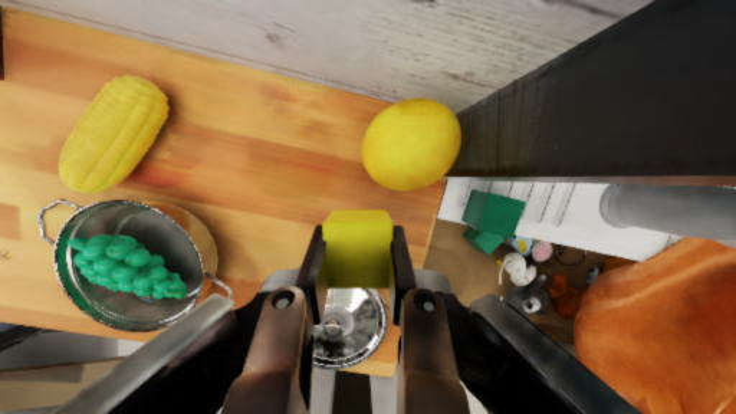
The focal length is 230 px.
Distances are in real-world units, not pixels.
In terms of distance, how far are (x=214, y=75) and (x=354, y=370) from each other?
0.280 meters

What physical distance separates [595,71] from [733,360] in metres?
0.301

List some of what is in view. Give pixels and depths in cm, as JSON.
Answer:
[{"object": "green toy", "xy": [105, 269], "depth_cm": 15.4}, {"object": "green cube", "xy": [486, 210], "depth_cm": 16.6}, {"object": "yellow cube", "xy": [347, 255], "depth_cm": 9.3}]

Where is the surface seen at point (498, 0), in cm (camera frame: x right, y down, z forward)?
(3.9, -6.2, 6.7)

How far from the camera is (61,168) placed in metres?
0.145

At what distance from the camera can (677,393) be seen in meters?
0.215

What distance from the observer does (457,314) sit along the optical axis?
6.7 cm

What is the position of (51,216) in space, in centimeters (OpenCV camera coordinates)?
(-25.4, 0.7, 18.1)

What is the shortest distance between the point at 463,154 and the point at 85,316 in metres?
0.338

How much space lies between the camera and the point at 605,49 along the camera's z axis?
0.221ft

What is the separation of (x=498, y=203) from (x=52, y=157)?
1.117ft

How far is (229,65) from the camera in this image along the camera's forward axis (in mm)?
168

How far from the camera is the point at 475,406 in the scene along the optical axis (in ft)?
3.075

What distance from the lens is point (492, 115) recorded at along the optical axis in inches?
4.80

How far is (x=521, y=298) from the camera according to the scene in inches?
11.02

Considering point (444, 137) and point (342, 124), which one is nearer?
point (444, 137)

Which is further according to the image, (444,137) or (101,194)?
(101,194)

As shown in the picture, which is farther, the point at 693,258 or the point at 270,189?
the point at 693,258
